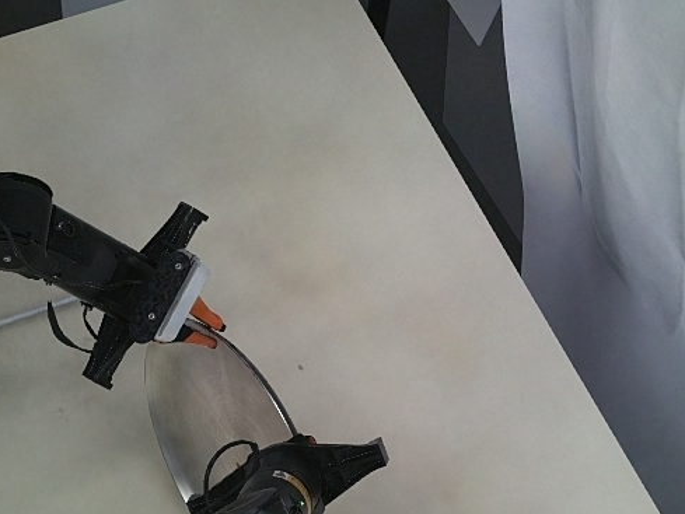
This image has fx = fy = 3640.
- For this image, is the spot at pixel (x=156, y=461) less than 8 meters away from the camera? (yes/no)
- Yes
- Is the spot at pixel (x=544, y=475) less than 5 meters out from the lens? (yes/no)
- Yes
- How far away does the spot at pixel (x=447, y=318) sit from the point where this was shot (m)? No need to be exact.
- 3.4 meters
